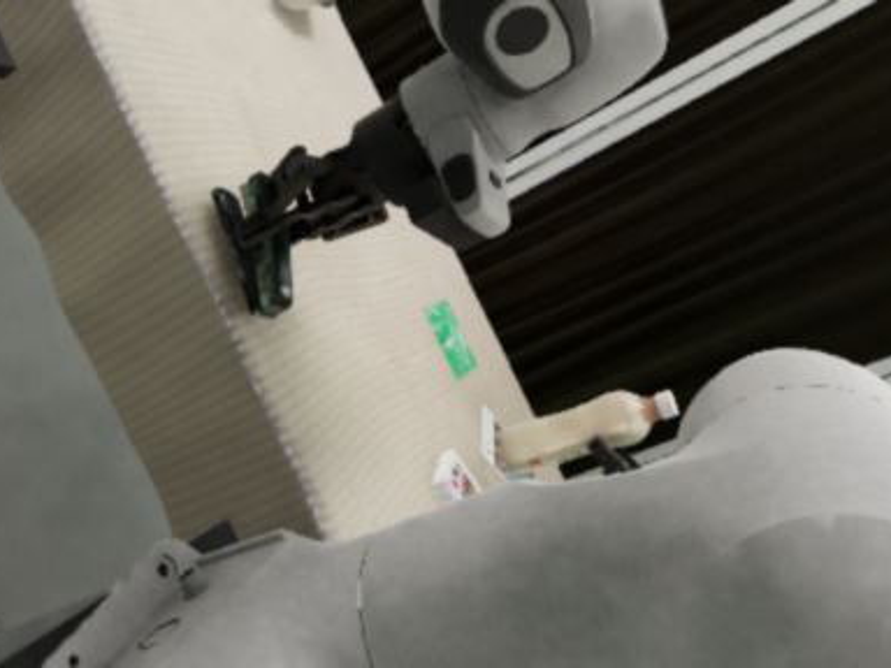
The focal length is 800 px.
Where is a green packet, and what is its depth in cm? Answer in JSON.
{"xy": [439, 321], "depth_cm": 100.6}
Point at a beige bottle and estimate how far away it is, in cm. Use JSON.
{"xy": [546, 448], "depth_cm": 97.2}
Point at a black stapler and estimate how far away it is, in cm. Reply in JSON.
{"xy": [265, 293], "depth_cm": 63.1}
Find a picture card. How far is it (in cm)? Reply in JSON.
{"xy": [493, 427], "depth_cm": 101.5}
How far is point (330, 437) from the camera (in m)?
0.689
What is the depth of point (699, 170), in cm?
128.8
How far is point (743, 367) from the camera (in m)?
0.377
